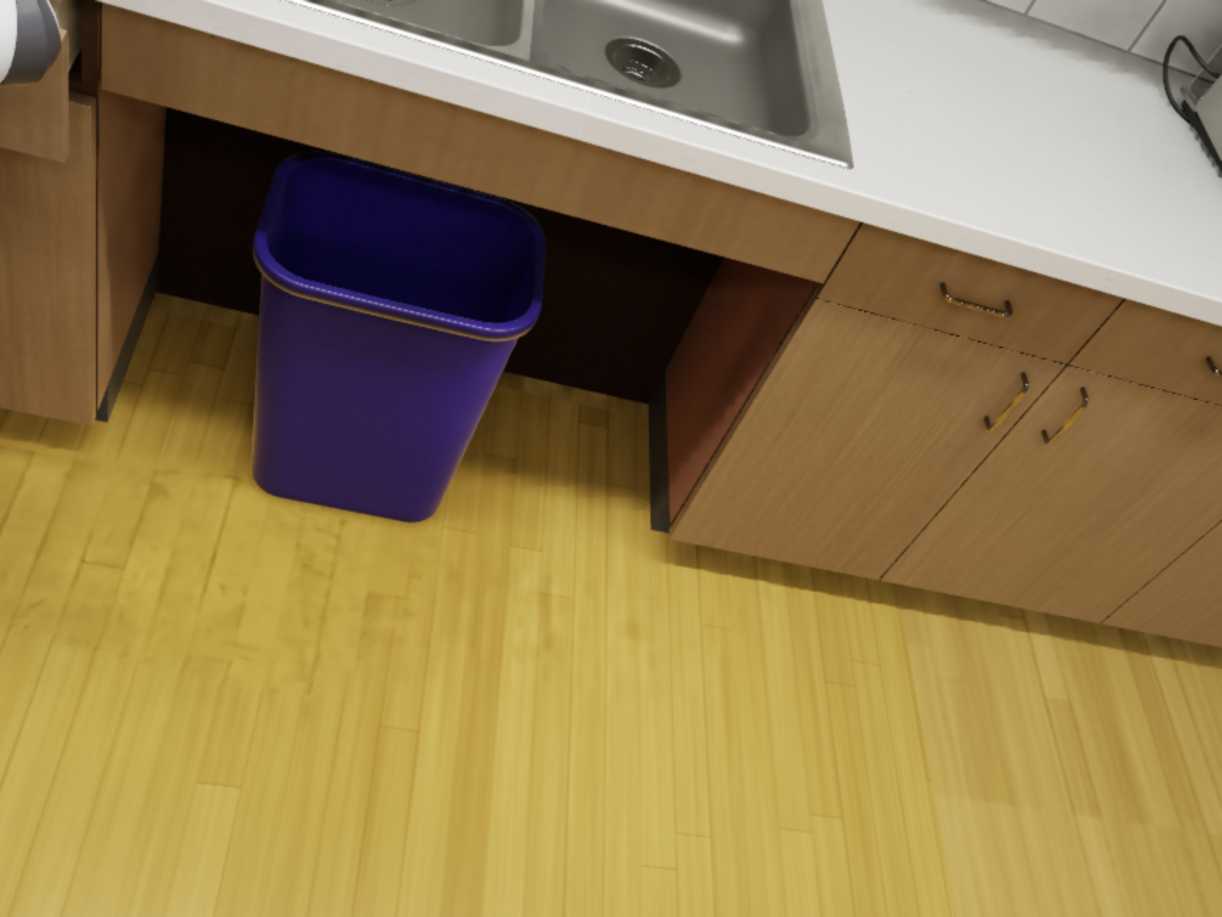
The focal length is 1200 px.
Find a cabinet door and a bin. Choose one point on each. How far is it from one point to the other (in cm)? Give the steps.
Cabinet door: at (1109, 452), depth ≈ 188.8 cm
Bin: at (357, 294), depth ≈ 154.8 cm
Difference across the image ≈ 111.7 cm
Depth difference = 188.8 - 154.8 = 34.0 cm
Straight-line distance = √(difference across the image² + depth difference²) = √(111.7² + 34.0²) = 116.8 cm
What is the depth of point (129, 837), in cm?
153.3
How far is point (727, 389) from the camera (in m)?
1.900
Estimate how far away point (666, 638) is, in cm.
201.7
